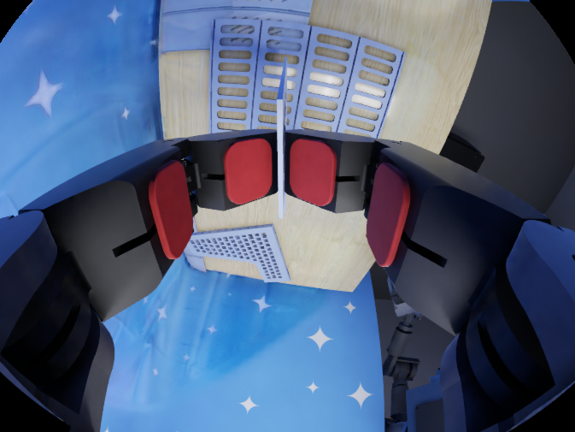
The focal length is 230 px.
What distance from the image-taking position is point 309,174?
11.9cm

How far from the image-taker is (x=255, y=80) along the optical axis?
1.172ft

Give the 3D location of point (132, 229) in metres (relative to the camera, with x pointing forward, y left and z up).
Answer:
(0.057, 0.045, -0.004)

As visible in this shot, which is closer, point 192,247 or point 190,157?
point 190,157

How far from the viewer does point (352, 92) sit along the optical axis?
1.168 feet

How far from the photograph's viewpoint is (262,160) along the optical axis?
12.2cm

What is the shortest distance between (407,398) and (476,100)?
143.6 cm

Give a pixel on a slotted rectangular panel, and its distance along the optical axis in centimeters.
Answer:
[252, 106], 39.1 centimeters

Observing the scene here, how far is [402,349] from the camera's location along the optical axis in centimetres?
71.8

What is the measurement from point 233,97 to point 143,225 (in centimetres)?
38.8

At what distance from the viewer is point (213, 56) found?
0.322 meters

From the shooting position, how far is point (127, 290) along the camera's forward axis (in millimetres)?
59

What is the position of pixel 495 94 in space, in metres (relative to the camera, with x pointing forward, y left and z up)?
(0.817, -1.219, 0.719)

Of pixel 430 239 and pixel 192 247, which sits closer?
pixel 430 239

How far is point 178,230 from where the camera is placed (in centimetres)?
7.9

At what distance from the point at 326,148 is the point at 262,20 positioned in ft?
1.111

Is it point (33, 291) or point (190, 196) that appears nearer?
point (33, 291)

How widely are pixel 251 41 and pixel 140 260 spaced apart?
0.397 m
